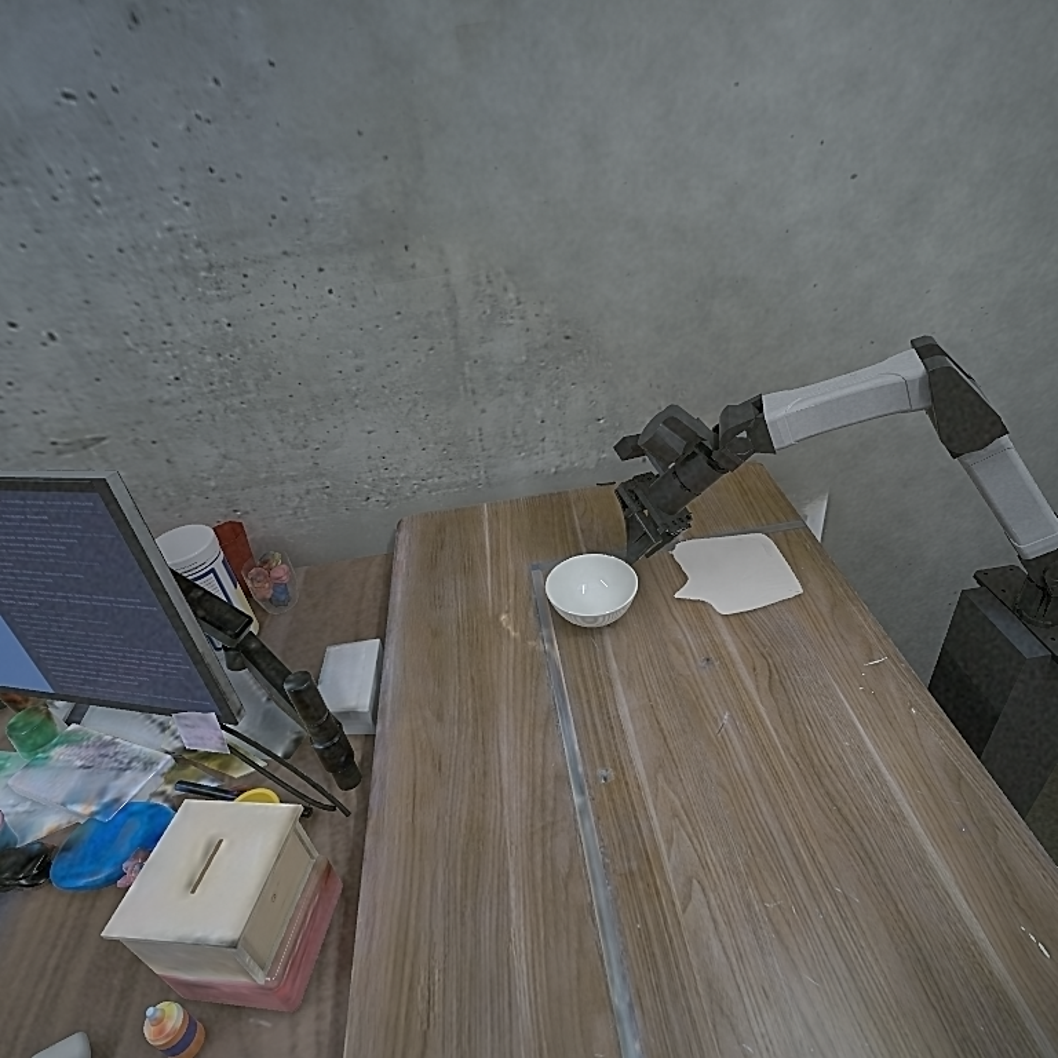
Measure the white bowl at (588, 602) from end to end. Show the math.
Actual span ≈ 13.8 cm
Opposite edges: (545, 590), (636, 590)
Apparent span = 636 − 545 = 91 px
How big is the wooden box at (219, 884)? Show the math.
Actual span ≈ 16.6 cm
Opposite edges: (150, 856), (291, 915)
Apparent span = √((291 − 150)² + (915 − 856)²) = 153 px
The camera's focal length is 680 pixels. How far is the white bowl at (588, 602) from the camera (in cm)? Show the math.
Distance = focal length × actual span / apparent span = 680 × 13.8 / 91 = 103.1 cm
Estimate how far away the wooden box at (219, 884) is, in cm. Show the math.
Distance = focal length × actual span / apparent span = 680 × 16.6 / 153 = 73.8 cm
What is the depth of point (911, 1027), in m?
0.606
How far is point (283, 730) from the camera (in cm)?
107.1
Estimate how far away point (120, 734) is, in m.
1.105
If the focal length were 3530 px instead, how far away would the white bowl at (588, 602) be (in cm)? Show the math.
Distance = focal length × actual span / apparent span = 3530 × 13.8 / 91 = 535.3 cm
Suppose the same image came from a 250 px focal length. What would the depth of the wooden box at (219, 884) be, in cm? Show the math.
Distance = focal length × actual span / apparent span = 250 × 16.6 / 153 = 27.1 cm
